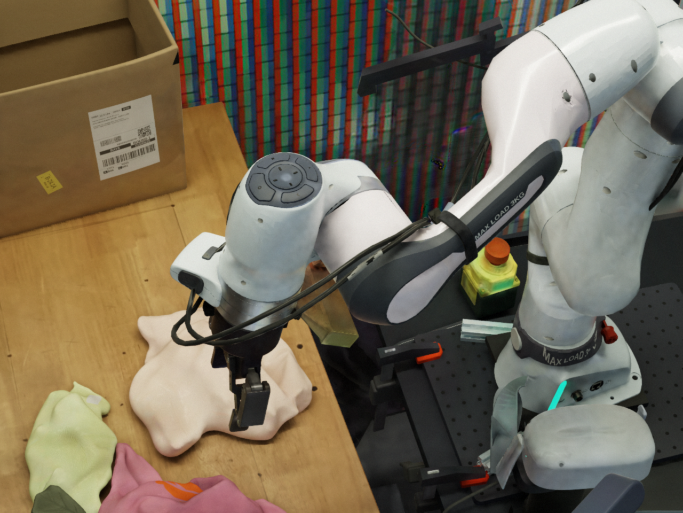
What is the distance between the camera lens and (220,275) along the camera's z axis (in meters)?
1.204

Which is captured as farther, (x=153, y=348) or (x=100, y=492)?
(x=153, y=348)

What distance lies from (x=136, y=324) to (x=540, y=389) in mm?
622

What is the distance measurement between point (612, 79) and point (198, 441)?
84.1 centimetres

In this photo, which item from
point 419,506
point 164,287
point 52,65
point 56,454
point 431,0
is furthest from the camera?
point 431,0

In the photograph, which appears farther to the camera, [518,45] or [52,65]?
[52,65]

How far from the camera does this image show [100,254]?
6.410 feet

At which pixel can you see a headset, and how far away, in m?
(560, 453), 1.559 m

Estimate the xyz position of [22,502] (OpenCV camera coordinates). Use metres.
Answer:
(-0.439, 0.337, 1.663)

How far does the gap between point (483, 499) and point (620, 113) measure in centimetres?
61.9

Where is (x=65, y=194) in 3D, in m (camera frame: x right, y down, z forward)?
(-0.442, -0.100, 1.935)

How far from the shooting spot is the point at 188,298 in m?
1.902

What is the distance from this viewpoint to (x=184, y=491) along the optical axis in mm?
1606

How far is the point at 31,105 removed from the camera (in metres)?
1.769

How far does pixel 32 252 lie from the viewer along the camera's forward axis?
1951mm

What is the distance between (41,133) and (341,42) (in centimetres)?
84.8

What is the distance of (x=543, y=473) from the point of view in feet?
5.175

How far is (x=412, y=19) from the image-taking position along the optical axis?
249.0 centimetres
